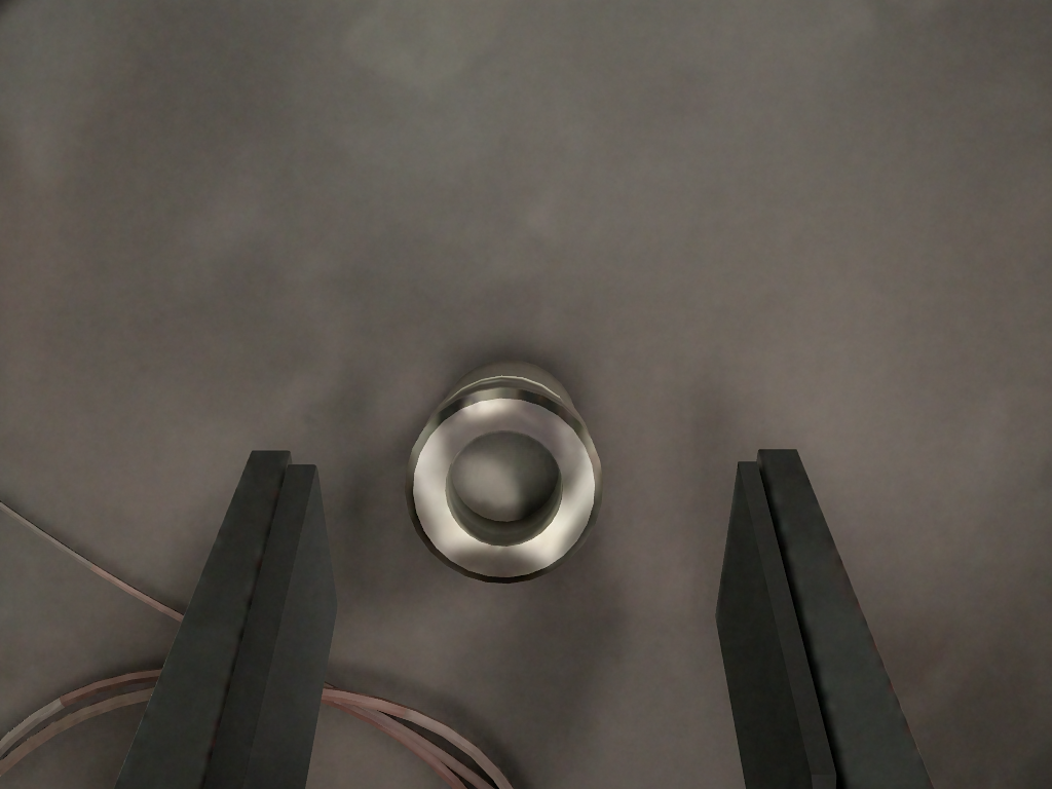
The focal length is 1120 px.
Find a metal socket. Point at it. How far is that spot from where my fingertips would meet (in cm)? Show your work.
Where the fingertips would meet: pixel (524, 535), depth ≈ 12.7 cm
Metal socket: pixel (502, 424), depth ≈ 12.1 cm
Ahead = object depth - fingertip depth = 12.1 - 12.7 = -0.6 cm
Right of the fingertips ≈ -0.2 cm
Down from the fingertips ≈ -1.3 cm
Distance = sqrt(ahead^2 + right^2 + down^2) = sqrt((-0.6)^2 + (-0.2)^2 + (-1.3)^2) = 1.4 cm
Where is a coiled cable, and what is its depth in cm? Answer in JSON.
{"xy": [442, 758], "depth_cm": 17.0}
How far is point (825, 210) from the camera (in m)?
0.163
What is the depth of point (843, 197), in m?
0.163
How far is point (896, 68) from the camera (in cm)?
16.1
